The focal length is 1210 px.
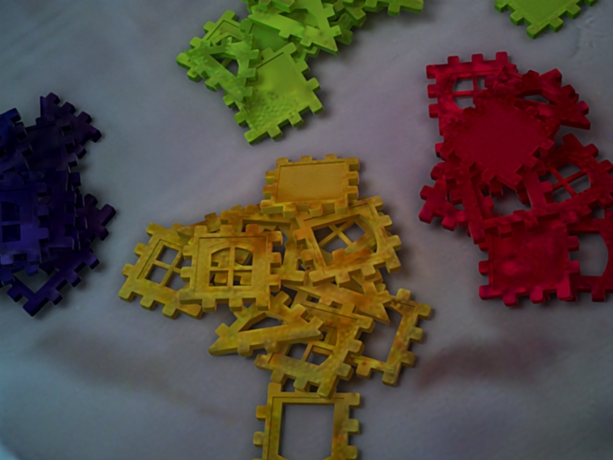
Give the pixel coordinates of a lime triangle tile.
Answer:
(224, 78)

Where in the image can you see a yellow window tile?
[258, 294]

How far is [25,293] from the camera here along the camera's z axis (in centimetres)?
67.9

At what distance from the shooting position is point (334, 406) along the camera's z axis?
62.8 centimetres

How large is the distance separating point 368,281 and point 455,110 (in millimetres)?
125

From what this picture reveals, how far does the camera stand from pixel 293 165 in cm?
70.2

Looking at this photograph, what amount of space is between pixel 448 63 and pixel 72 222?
242 millimetres

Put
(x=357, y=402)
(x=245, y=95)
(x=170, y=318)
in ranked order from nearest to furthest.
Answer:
(x=357, y=402) < (x=170, y=318) < (x=245, y=95)

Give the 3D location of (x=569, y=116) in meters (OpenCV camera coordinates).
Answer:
(0.147, -0.063, 0.675)

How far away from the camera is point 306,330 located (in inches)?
25.14

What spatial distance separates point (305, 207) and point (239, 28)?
0.145m

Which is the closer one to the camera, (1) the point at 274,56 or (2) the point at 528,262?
(2) the point at 528,262

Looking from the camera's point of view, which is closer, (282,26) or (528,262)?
(528,262)

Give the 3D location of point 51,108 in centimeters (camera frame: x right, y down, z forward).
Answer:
(-15.8, -7.6, 74.9)

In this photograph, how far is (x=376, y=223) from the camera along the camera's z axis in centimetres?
66.8

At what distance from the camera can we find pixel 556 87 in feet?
2.260

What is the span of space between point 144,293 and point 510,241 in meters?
0.204

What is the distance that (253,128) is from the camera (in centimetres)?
71.9

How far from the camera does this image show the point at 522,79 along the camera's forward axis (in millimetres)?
699
